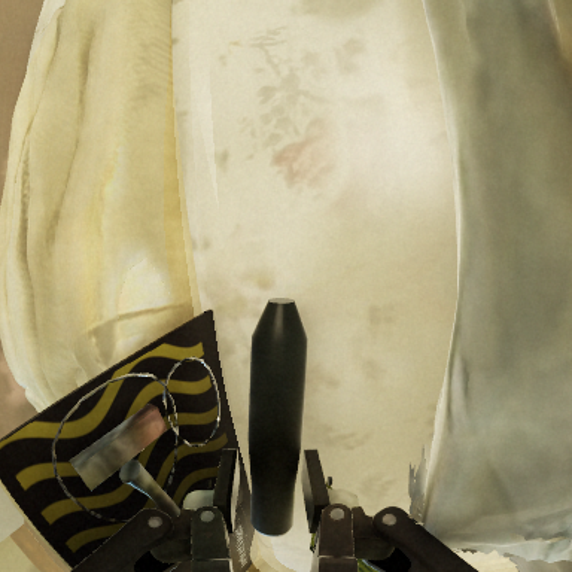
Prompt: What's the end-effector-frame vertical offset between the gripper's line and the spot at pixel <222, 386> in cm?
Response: up: 3.4 cm

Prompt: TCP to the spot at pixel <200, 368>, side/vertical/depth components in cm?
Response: left: 3.2 cm; up: 4.8 cm; forward: 1.0 cm

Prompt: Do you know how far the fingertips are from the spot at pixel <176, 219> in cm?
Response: about 12.6 cm

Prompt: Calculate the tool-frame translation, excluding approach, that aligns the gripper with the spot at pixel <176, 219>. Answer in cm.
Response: left: 4.4 cm; up: 11.5 cm

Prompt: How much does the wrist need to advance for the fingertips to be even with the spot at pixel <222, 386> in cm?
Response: about 1.9 cm

